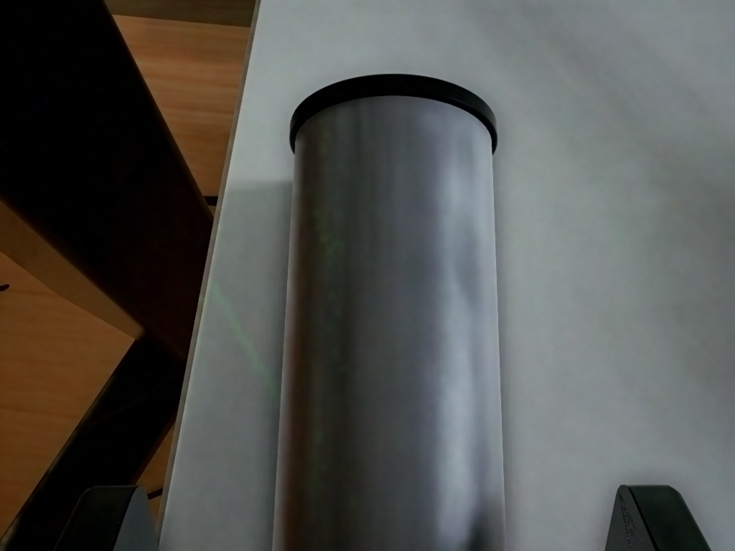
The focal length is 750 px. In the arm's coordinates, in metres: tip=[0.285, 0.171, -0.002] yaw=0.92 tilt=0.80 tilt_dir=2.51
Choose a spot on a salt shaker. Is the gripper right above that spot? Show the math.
Salt shaker: at (400, 191)
Spot straight below the gripper: (378, 516)
Offset right in the image ≈ 0.003 m
Offset up in the image ≈ 0.041 m
Image right, in the arm's axes = (cos(yaw), sin(yaw)) = (cos(0.92), sin(0.92)) = (0.606, 0.796)
Image up, in the arm's axes = (-sin(yaw), cos(yaw)) = (-0.796, 0.606)
Move = offset right × image right + offset up × image up = 0.003 × (0.606, 0.796) + 0.041 × (-0.796, 0.606) = (-0.031, 0.027) m
New position = tip + move = (0.285, 0.171) + (-0.031, 0.027) = (0.254, 0.198) m
Distance to move = √((-0.031)² + 0.027²) = 0.041 m
Lined up (within 0.02 m)? 0.041 ≥ 0.02, so no
